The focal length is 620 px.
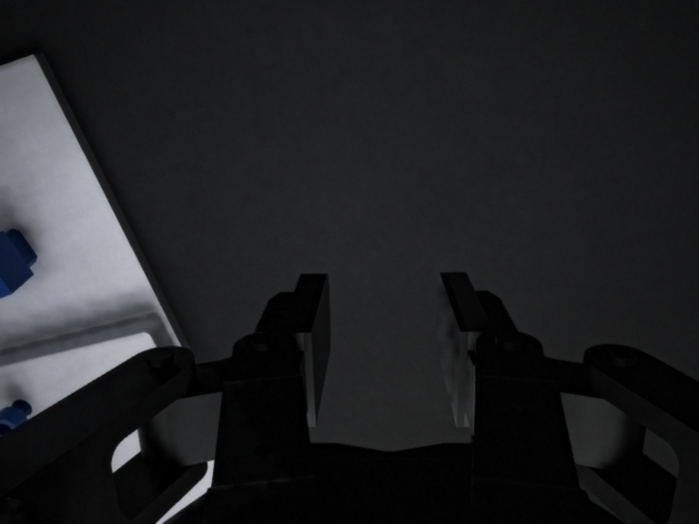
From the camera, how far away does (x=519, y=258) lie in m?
0.250

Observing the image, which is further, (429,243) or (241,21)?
(429,243)

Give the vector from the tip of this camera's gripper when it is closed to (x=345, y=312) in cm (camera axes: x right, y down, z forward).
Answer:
(-1.0, 0.8, 11.3)

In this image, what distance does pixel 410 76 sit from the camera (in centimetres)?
22.1

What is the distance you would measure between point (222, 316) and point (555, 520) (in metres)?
0.225

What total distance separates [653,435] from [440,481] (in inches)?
9.74

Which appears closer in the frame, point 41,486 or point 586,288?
point 41,486

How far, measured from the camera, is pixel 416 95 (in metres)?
0.224

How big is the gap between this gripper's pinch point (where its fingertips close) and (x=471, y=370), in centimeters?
4.0

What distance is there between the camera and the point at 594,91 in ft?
0.719

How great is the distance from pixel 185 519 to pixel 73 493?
0.024 meters

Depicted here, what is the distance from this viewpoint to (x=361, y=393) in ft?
0.940

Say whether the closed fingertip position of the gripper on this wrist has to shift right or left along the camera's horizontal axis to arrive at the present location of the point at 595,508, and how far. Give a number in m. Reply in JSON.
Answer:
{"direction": "right", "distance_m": 0.022}

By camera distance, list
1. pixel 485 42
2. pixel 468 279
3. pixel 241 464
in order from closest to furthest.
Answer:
pixel 241 464 → pixel 468 279 → pixel 485 42

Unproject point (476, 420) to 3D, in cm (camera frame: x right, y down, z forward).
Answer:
(1.7, 2.1, 8.3)

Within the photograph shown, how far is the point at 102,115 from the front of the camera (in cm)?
23.6

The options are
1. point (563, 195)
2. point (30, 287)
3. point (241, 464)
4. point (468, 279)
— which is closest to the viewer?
point (241, 464)

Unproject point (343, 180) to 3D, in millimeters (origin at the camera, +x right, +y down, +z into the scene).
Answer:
(-2, -32, 241)

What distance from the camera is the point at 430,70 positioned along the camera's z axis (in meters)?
0.220

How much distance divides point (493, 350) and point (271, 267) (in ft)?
0.525

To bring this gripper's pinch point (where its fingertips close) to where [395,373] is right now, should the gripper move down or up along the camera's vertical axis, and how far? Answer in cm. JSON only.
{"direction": "down", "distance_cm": 3.7}

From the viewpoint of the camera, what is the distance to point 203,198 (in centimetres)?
24.8

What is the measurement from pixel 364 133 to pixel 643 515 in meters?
0.165

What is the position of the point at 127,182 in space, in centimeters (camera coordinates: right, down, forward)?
(-8.9, -3.2, 24.7)

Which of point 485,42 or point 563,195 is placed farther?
point 563,195

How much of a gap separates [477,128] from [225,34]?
9.7 centimetres

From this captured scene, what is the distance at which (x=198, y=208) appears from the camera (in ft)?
0.822
